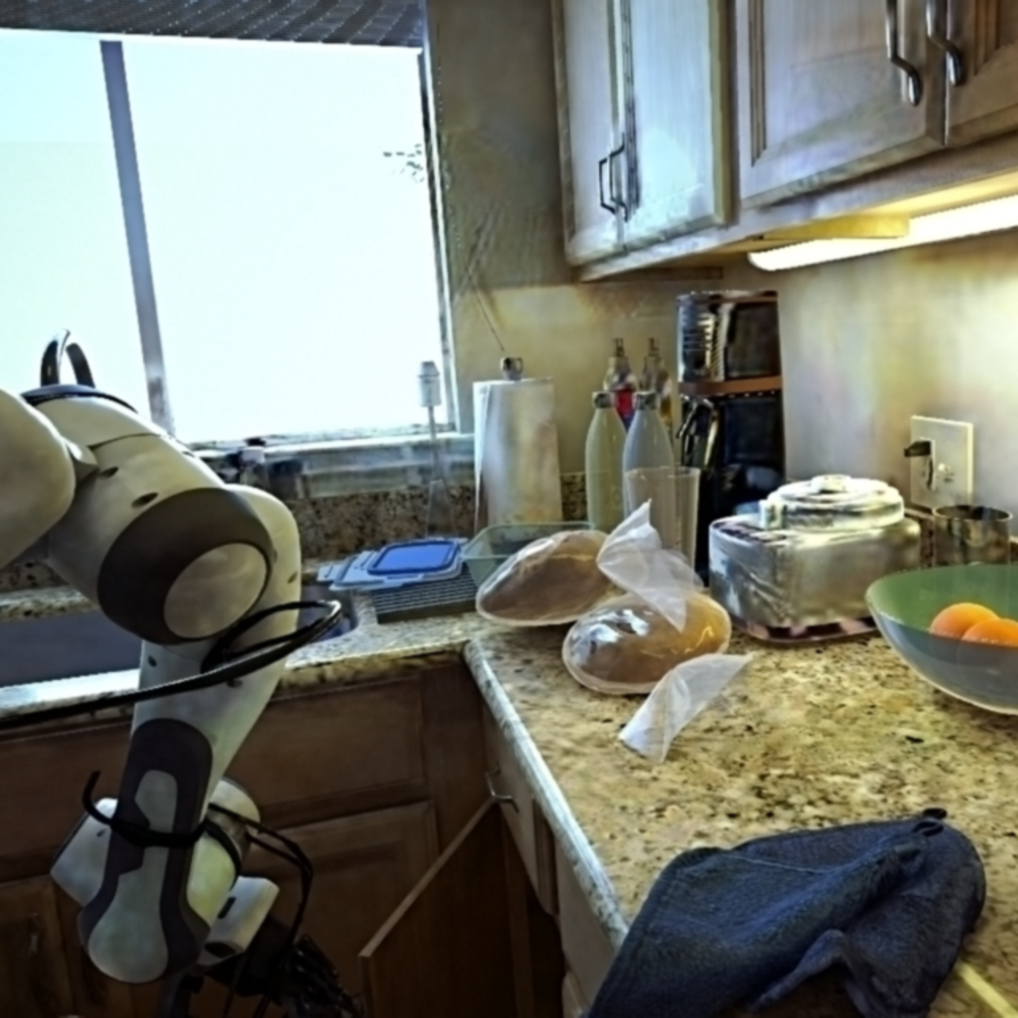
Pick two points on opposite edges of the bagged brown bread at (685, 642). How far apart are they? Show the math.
Real size ≈ 15.3 cm
Endpoints: (615, 694), (727, 612)
Size in pixels = √((727 - 615)² + (694 - 612)²) = 139 px
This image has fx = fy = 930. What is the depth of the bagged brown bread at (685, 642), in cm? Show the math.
Distance from the camera = focal length · real size / size in pixels = 930 · 15.3 / 139 = 102.4 cm
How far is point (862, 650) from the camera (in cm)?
107.6
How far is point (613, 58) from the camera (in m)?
1.393
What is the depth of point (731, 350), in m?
1.312
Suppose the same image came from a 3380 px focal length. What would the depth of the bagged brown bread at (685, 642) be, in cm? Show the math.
Distance from the camera = focal length · real size / size in pixels = 3380 · 15.3 / 139 = 372.0 cm
